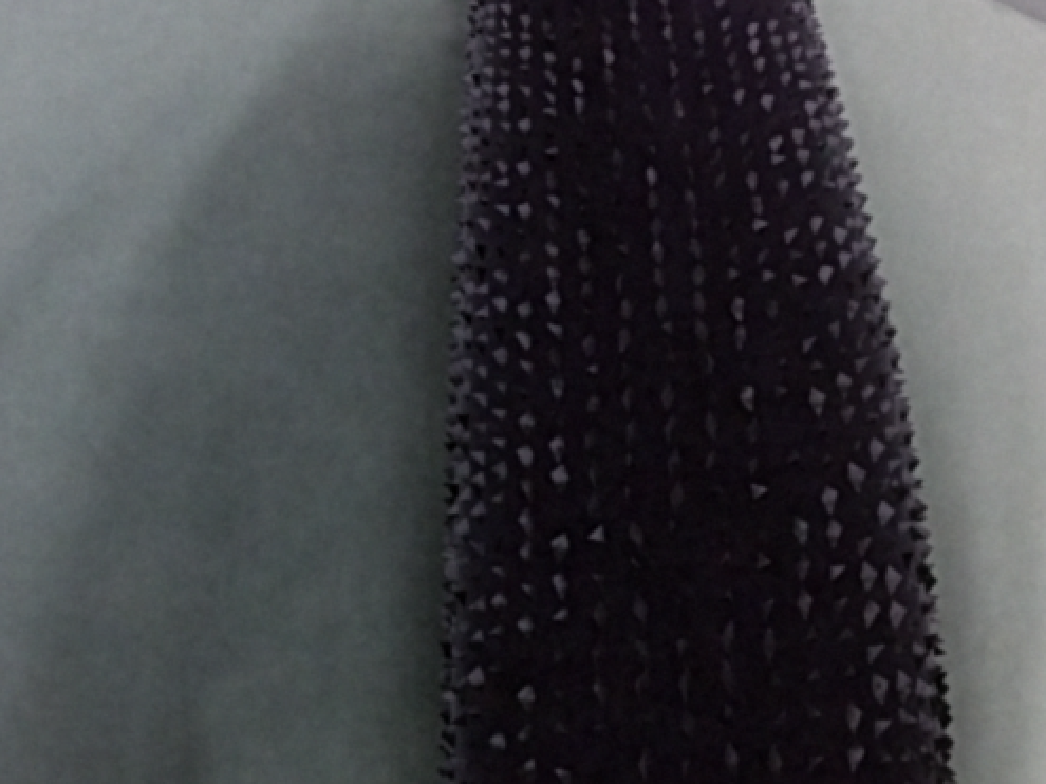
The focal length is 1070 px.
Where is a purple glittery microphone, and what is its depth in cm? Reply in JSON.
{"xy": [656, 419], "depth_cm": 7.1}
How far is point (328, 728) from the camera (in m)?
0.10
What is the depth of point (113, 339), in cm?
11.2
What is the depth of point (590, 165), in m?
0.08
